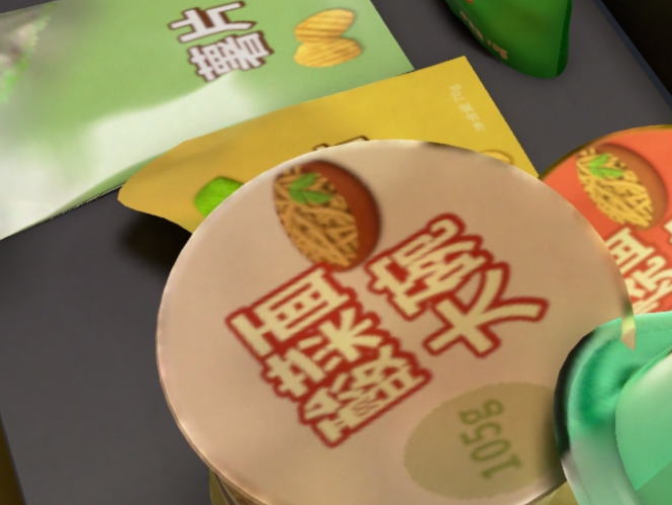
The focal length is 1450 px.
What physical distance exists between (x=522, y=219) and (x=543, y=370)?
0.057 meters

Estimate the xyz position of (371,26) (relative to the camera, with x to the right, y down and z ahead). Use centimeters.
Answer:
(1.9, -11.9, 76.5)

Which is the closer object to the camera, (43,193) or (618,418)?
(618,418)

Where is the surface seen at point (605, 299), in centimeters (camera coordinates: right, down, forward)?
(8.2, 1.4, 43.9)

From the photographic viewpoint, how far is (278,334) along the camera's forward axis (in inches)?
17.07

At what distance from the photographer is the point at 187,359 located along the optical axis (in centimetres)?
42.8

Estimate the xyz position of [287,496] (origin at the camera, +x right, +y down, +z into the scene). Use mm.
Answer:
(-13, 67, 400)

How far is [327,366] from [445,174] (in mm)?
83

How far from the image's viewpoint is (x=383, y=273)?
1.466 feet

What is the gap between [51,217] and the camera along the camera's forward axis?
2.311 feet

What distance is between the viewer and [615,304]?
438 mm

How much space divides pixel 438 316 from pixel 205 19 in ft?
1.165

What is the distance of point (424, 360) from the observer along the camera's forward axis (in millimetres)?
427

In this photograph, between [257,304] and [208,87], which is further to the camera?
[208,87]

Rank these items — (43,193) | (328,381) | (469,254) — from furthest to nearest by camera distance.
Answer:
(43,193), (469,254), (328,381)

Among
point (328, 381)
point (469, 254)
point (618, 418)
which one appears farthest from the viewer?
point (469, 254)

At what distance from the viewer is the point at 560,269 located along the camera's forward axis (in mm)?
447

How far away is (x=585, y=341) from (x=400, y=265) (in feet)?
0.207

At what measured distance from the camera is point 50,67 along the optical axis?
0.733 metres

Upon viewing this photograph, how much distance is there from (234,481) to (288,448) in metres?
0.018

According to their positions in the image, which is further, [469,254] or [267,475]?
[469,254]

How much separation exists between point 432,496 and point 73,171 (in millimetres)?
364

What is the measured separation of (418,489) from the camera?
401 mm
